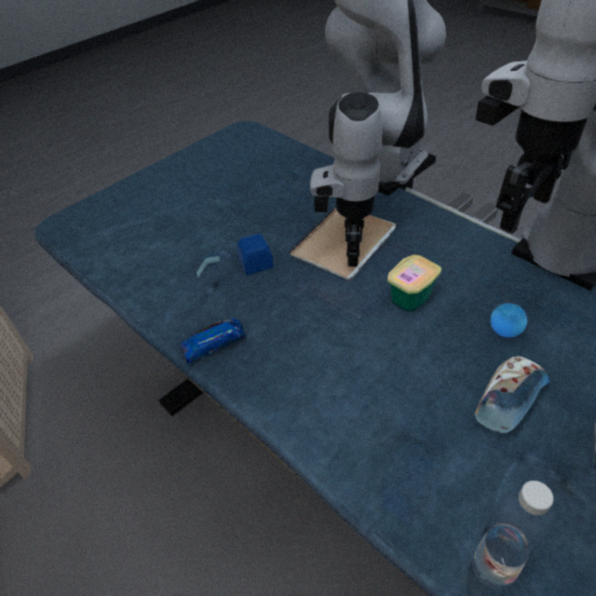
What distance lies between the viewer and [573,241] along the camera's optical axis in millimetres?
1023

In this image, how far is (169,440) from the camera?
1.700 m

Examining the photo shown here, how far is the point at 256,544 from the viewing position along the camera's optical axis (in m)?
1.461

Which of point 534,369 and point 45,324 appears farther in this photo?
point 45,324

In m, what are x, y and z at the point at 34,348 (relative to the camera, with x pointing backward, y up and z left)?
(-1.999, -0.191, 0.992)

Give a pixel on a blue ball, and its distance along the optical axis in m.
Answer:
[508, 314], 0.939 m

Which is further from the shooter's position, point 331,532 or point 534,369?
point 331,532

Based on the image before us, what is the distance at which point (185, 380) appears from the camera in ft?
5.983

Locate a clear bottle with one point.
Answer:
(525, 524)

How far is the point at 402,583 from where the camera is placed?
1.374 metres

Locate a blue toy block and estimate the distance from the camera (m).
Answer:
[261, 253], 1.105 m

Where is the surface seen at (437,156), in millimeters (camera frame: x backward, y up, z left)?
(-2786, 741, -732)

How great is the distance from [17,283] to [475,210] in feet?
6.737

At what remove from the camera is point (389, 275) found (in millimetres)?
1006

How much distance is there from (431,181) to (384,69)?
150.7 cm

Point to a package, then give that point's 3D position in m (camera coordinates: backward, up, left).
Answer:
(507, 400), at (-0.814, -0.158, -0.322)

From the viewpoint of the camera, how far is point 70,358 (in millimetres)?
1958

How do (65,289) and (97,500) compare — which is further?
(65,289)

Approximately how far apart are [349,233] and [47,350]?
1451mm

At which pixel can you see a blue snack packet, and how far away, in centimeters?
(216, 339), 97.7 centimeters

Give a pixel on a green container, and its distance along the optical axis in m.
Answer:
[411,304], 1.016 m

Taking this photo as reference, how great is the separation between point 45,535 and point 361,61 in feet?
4.939

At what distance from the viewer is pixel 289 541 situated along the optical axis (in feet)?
4.794
